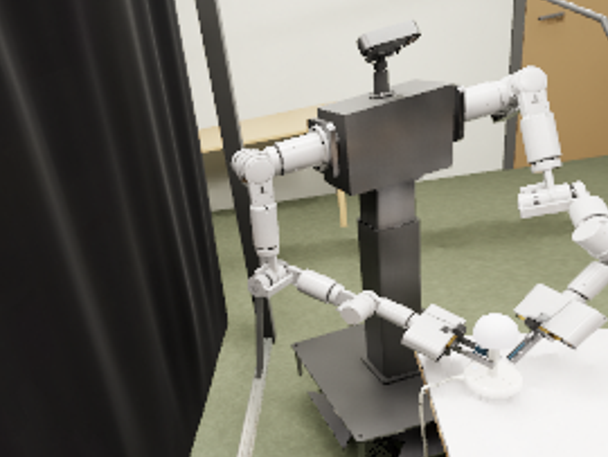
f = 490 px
Question: Of point <501, 104> and point <388, 43>, which one is farther from the camera?
Answer: Of point <388, 43> and point <501, 104>, the camera is farther from point <501, 104>.

Question: Are the camera and point <379, 386> more than 1m apart?
Answer: yes

Question: Using depth, how far is the white table lamp at pixel <492, 329> from point <379, 386> in meters?
Answer: Straight-line distance, the white table lamp at pixel <492, 329> to point <379, 386>: 0.7m.

Question: What's the camera's distance to point <602, 413> in meters?
Answer: Along the camera's viewing axis, point <602, 413> is 1.3m out.

Question: The white table lamp at pixel <492, 329> is how far from the camera in meters?
Answer: The picture puts the white table lamp at pixel <492, 329> at a depth of 1.3m.

Question: Determine whether point <577, 435> is located at a distance greater than 2.5m from the camera.
Answer: no

Question: What is the distance between the camera and point <428, 151> in meters?
Answer: The camera sees point <428, 151> at a depth of 1.6m.

Question: I want to know how far point <528, 343> is from the camera. Give it in meters.
Answer: Point <528, 343> has a depth from the camera of 1.4m.

